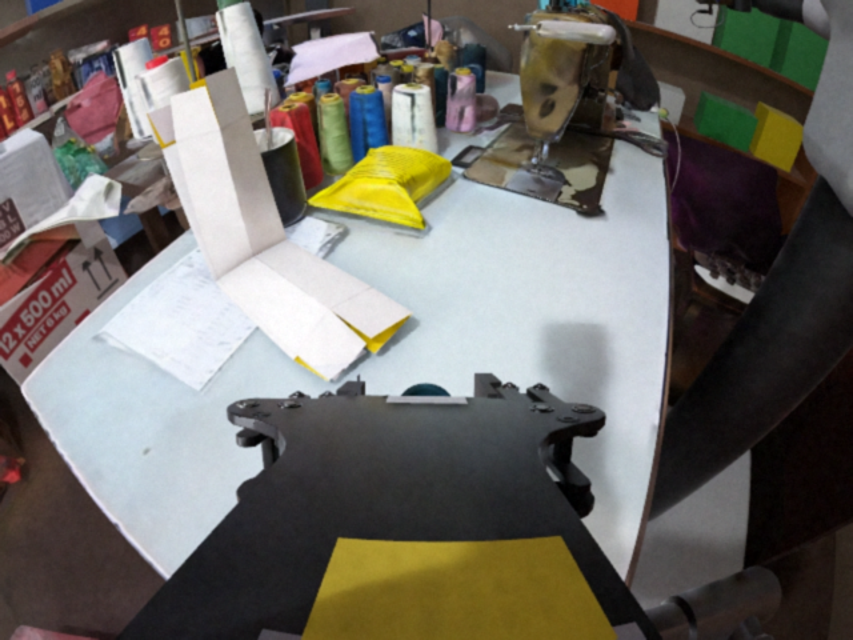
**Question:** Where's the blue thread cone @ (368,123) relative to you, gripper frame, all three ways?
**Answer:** 2.8 inches left, 10.5 inches up, 13.0 inches forward.

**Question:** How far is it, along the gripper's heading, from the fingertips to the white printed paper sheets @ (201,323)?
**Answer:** 6.5 inches.

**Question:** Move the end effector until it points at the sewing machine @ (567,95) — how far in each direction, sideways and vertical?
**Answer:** 6.5 inches right, 10.9 inches up.

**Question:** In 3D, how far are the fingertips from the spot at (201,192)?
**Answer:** 11.1 inches.

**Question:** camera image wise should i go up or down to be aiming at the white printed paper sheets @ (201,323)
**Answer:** Up.

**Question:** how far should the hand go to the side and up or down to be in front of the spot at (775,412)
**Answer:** 15.4 inches right, 3.2 inches down.

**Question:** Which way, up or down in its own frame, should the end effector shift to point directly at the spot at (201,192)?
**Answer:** Up.

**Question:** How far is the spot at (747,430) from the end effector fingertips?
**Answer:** 17.4 inches.

